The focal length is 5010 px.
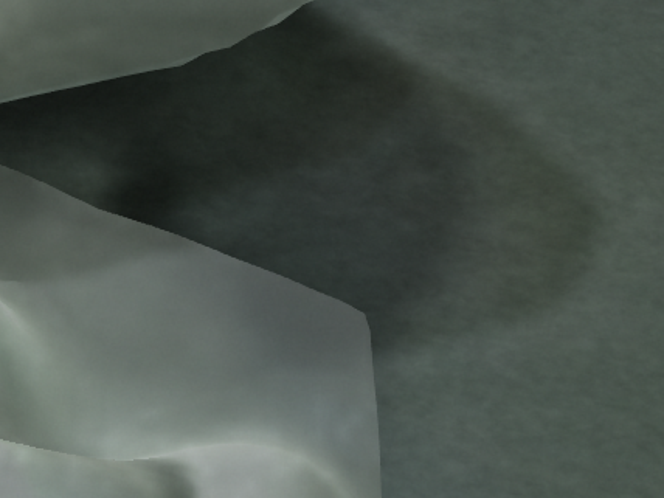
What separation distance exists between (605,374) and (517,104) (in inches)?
2.51

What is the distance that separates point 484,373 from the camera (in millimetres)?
665

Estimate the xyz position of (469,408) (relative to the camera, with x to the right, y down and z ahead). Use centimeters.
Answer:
(1.8, 2.1, 65.9)

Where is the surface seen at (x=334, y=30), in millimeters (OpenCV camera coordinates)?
(0, -32, 729)

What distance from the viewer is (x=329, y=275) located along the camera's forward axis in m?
0.680

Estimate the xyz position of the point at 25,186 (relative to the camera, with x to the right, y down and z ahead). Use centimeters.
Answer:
(-4.0, -0.8, 65.2)

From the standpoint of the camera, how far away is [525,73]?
72.5cm

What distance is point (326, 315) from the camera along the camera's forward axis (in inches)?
25.05

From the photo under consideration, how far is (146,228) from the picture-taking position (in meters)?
0.648

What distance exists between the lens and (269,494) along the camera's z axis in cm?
57.7

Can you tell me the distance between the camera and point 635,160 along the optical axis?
2.328 ft

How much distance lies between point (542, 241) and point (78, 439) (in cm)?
10.6

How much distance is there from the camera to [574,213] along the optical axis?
69.7 centimetres

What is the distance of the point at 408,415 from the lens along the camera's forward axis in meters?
0.656

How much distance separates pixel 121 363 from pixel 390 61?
112 millimetres
